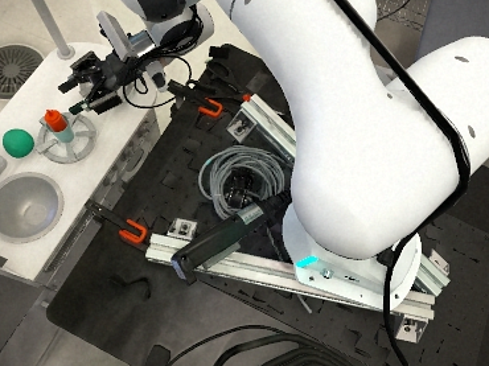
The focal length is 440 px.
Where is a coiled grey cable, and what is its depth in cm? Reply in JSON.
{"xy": [261, 153], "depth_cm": 79.3}
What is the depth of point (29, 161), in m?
1.031
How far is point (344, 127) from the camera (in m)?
0.340
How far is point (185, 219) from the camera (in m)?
0.742
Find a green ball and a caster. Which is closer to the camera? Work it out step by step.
Green ball: pixel (19, 140), depth: about 98.7 cm
Caster: pixel (242, 179), depth: about 74.7 cm
Compare the depths: 74.7 < 98.7
Closer: caster
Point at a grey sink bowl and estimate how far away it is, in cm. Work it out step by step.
Pixel: (27, 202)
Opposite edges: (23, 172), (23, 243)
Apparent size = 243 - 172 = 71 px
Real size: about 16.5 cm
Depth = focal length * real size / apparent size = 440 * 16.5 / 71 = 102.3 cm
